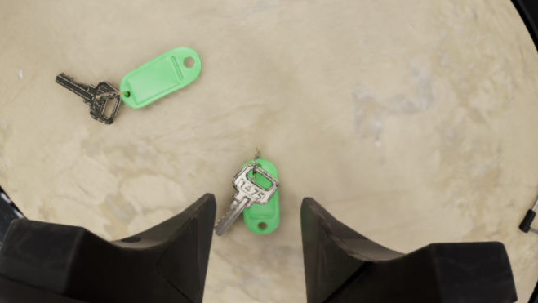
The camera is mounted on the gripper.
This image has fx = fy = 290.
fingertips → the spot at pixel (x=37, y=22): 183 mm
